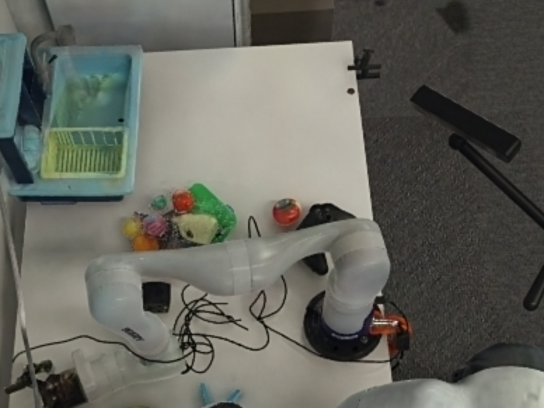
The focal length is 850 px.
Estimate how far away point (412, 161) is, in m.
2.769
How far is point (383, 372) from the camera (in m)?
1.688
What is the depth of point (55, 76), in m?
1.942
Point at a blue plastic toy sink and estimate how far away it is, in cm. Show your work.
Pixel: (80, 98)
Opposite edges: (51, 204), (62, 25)
Size in pixels = sqrt((62 - 51)^2 + (204 - 25)^2) = 179 px
True size: about 38.8 cm
Distance = focal length * true size / size in pixels = 850 * 38.8 / 179 = 184.2 cm
